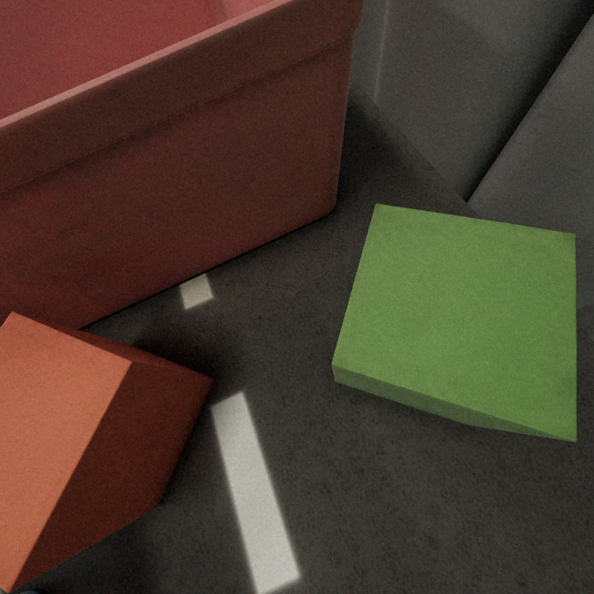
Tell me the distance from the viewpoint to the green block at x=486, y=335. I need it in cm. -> 7.3 cm
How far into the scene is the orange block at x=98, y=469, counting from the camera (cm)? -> 8.3 cm
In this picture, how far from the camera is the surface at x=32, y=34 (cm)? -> 20.7 cm
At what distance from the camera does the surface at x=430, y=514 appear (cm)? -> 10.7 cm
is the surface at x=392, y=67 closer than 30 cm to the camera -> yes
